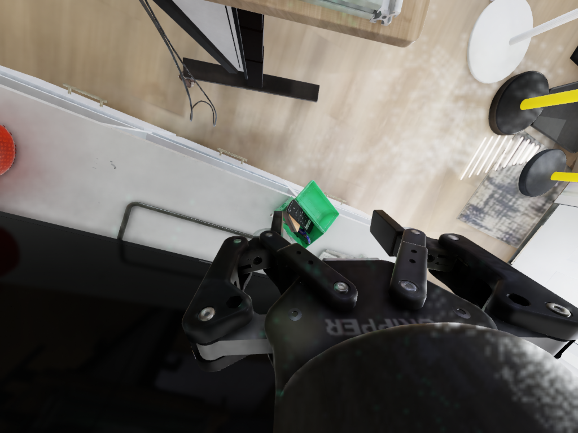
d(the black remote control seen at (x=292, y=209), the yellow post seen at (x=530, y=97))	181.8 cm
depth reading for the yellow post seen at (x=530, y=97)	117.9 cm
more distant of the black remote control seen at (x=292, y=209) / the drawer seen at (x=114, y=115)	the drawer
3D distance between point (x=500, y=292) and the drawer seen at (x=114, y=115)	91.0 cm
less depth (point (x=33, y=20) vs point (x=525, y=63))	point (x=33, y=20)
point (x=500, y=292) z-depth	7.3 cm
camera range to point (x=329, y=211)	58.5 cm
